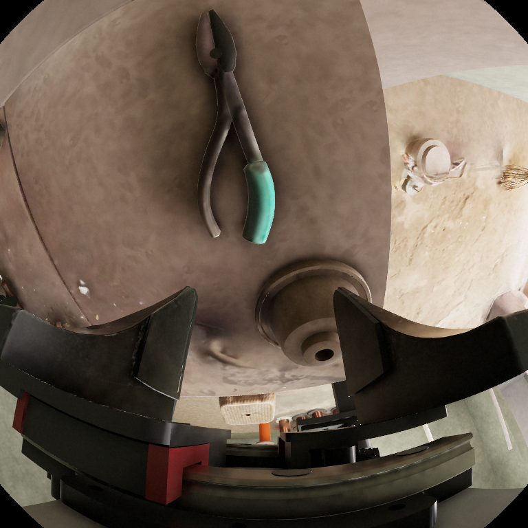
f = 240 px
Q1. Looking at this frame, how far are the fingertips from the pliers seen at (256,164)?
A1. 77 mm

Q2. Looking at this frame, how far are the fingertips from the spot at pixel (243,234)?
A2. 51 mm

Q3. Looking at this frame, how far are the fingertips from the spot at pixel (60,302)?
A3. 282 mm

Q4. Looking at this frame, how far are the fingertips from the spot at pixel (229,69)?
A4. 139 mm

